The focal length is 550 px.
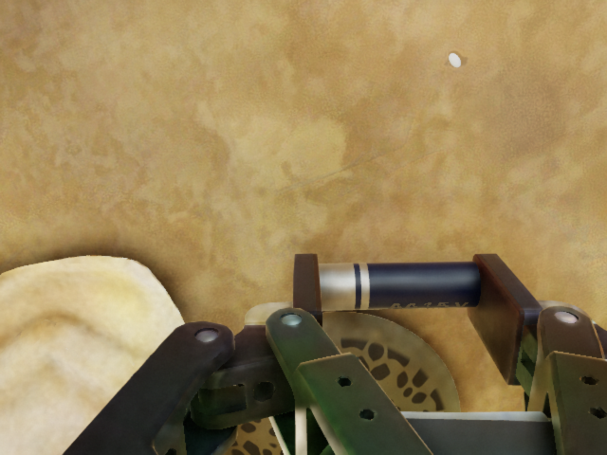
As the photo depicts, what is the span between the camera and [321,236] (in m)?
0.20

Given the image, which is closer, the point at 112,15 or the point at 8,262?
the point at 112,15

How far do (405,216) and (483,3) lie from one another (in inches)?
2.88

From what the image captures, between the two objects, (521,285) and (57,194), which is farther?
(57,194)

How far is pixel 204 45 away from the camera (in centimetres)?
17.7

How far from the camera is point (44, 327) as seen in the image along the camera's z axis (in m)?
0.19

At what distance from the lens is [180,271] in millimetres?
197

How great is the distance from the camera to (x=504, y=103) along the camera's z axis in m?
0.18

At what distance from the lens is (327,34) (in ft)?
0.58

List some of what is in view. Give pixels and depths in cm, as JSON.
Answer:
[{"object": "battery", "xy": [402, 277], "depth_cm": 16.1}]

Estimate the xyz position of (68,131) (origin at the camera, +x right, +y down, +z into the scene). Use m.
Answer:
(-0.078, -0.032, 0.183)

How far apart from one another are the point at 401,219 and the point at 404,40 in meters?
0.06

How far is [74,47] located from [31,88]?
2.0 cm

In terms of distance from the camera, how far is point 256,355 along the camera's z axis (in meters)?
0.12

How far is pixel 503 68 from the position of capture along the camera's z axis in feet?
0.59

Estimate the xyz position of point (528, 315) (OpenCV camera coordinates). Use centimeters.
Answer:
(5.4, 2.1, 13.2)

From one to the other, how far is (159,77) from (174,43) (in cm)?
1.2

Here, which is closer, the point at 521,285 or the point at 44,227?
the point at 521,285
